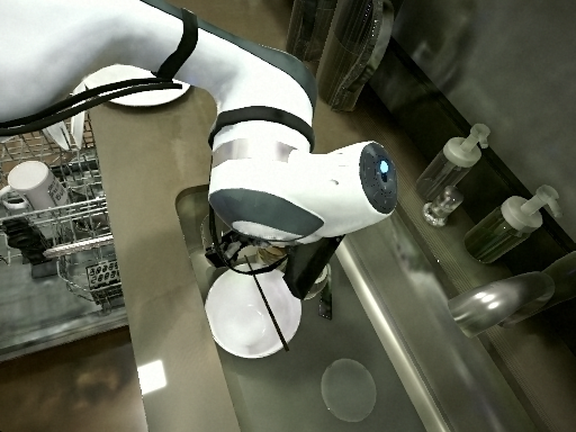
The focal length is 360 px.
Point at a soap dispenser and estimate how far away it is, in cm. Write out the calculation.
Pixel: (434, 176)
Endpoints: (423, 197), (484, 125)
Apparent size = sqrt((484 - 423)**2 + (197 - 125)**2) = 94 px
Actual size ~ 16.2 cm
Distance from the camera = focal length * actual size / apparent size = 360 * 16.2 / 94 = 62.0 cm
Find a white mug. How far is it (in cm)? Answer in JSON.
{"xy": [26, 180], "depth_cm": 78.5}
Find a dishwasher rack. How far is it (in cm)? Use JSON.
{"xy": [39, 246], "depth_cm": 73.4}
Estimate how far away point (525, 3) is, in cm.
54.2
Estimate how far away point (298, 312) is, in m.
0.641
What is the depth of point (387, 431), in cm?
64.9
